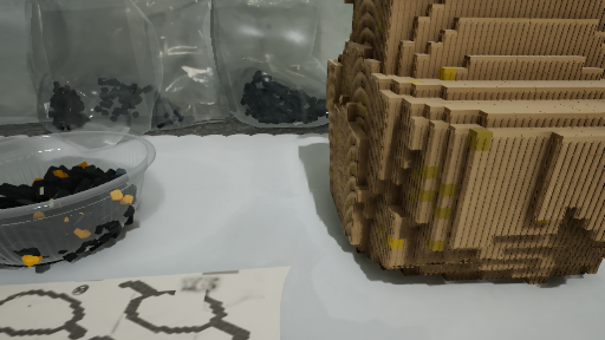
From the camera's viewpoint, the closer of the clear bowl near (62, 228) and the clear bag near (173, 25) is the clear bowl.
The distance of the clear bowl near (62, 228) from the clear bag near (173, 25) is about 37.0 centimeters.
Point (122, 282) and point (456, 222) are 19.5 centimeters apart.
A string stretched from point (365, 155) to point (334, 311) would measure 9.2 centimeters.
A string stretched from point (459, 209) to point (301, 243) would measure 12.9 centimeters.
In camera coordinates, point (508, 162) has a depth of 14.6 centimeters.
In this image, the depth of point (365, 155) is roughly 20.8 centimeters.
